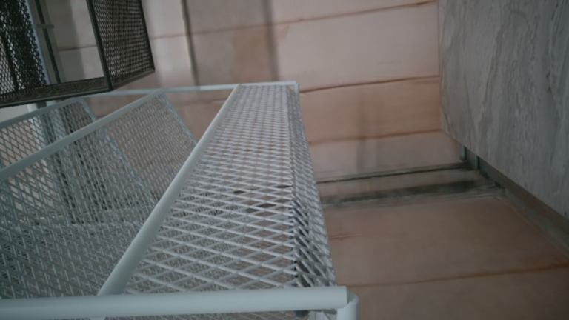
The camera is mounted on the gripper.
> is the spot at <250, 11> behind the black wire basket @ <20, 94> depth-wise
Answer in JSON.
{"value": true}
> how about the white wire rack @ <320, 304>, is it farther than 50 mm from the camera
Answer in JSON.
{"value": true}
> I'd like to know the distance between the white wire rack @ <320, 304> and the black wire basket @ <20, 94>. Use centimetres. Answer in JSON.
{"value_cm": 36.3}
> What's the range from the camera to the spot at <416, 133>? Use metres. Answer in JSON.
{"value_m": 0.445}
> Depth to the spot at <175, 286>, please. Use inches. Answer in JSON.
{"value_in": 3.4}
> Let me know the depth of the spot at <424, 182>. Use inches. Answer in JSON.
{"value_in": 16.9}
